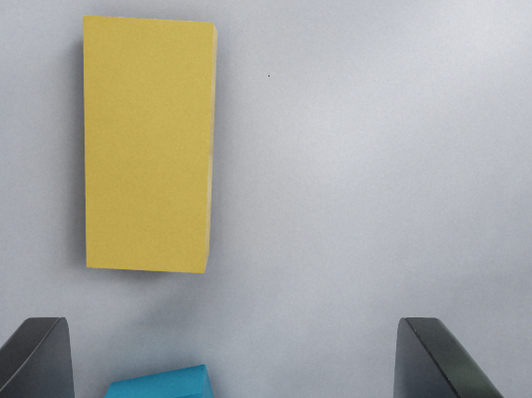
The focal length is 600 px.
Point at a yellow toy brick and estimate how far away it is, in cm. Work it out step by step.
Pixel: (167, 226)
Endpoints: (140, 270), (150, 18)
Apparent span = sqrt((150 - 140)^2 + (270 - 18)^2) = 252 px
Actual span: about 6.4 cm
Depth = focal length * actual span / apparent span = 600 * 6.4 / 252 = 15.2 cm
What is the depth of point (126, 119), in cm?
15.2
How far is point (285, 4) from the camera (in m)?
0.168
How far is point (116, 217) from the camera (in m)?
0.158
